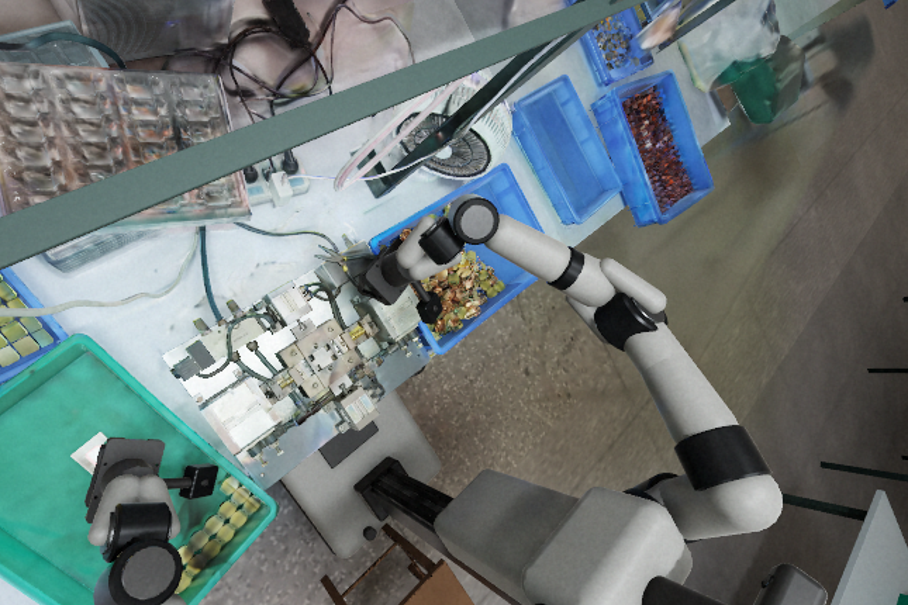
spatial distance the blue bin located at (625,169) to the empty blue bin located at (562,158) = 0.24 m
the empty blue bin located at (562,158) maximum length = 0.37 m
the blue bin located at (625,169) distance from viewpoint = 1.36 m
